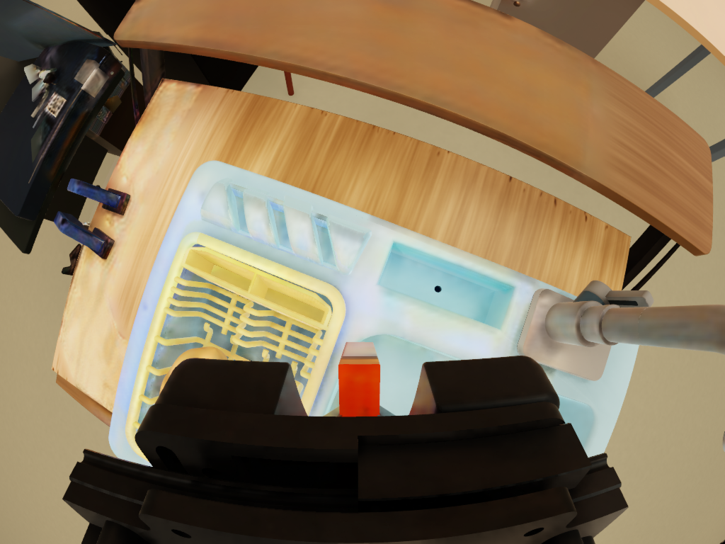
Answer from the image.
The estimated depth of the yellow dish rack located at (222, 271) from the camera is 26.1 cm.
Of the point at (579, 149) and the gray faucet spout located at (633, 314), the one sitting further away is the point at (579, 149).
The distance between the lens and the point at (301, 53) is 23.4 cm.
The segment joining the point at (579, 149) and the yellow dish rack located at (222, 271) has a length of 29.8 cm.
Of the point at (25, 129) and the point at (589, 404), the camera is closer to the point at (589, 404).
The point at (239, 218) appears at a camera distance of 23.2 cm.
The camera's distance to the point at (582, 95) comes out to 23.2 cm.
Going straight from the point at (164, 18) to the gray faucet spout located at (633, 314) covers 43.7 cm.
